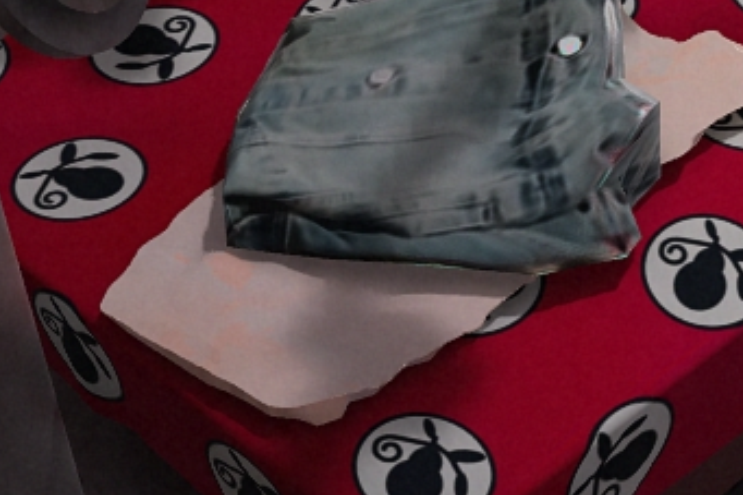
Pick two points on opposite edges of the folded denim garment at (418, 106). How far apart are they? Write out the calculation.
Real size ≈ 35.8 cm
Opposite edges: (246, 96), (659, 121)
Size in pixels = √((659 − 246)² + (121 − 96)²) = 414 px
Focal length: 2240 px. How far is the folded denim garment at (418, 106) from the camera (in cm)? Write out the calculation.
Depth = focal length × real size ÷ size in pixels = 2240 × 35.8 ÷ 414 = 193.7 cm
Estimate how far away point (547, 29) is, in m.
1.88
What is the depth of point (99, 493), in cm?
196.2
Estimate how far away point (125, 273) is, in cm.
179.1
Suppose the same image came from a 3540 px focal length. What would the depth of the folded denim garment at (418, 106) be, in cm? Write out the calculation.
Depth = focal length × real size ÷ size in pixels = 3540 × 35.8 ÷ 414 = 306.1 cm
